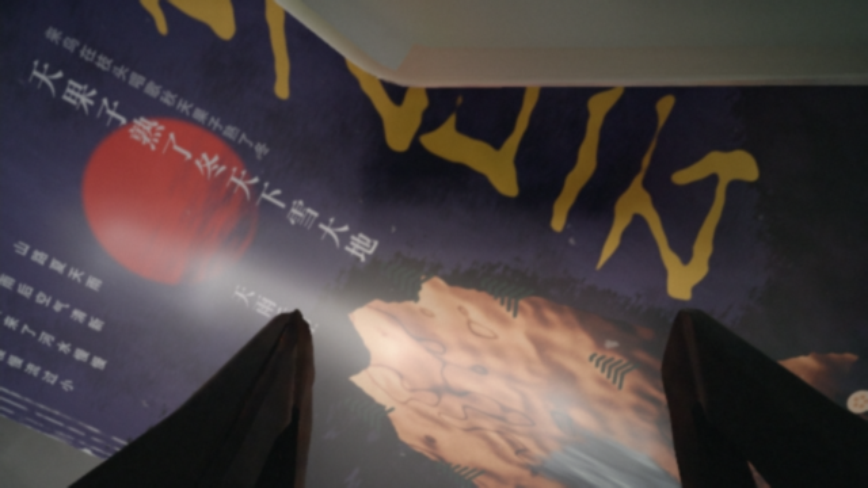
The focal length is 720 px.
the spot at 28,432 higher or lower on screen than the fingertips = lower
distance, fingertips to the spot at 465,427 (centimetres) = 5
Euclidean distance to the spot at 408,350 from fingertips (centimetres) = 4
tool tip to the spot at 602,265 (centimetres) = 4
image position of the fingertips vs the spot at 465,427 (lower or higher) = higher
